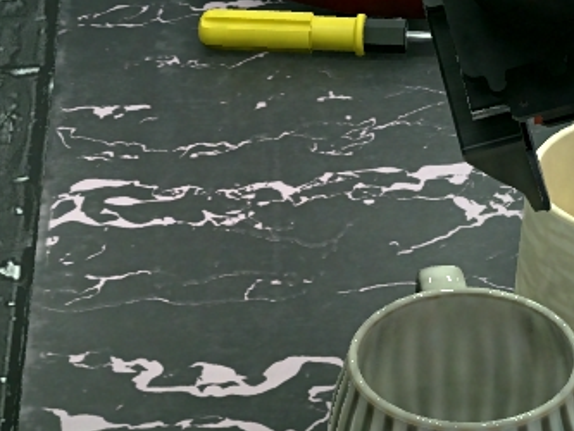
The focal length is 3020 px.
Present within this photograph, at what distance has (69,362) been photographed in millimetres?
1252

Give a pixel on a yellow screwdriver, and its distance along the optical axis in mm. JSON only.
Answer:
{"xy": [243, 33], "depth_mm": 1449}

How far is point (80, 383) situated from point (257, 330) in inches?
3.16

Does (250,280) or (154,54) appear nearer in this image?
(250,280)

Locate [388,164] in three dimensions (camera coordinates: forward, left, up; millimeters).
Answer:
(1371, -46, 23)

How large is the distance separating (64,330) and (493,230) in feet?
0.64

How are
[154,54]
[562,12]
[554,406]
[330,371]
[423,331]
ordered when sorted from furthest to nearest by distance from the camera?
[154,54]
[330,371]
[423,331]
[554,406]
[562,12]

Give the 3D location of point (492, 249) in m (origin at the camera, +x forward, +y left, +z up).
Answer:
(1.311, -0.089, -0.015)

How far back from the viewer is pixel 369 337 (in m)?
1.13

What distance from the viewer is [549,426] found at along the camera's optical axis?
1076 millimetres

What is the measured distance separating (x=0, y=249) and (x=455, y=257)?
0.20 metres

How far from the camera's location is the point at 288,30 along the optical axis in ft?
4.75

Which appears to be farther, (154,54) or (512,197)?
(154,54)

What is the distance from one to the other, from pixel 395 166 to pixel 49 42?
0.21 meters

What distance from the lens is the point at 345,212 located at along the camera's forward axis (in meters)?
1.34

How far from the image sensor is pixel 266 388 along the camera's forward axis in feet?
4.04

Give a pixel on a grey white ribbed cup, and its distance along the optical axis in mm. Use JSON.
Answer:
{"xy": [512, 390], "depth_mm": 1163}

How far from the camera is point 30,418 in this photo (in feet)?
4.01

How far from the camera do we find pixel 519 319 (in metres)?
1.14
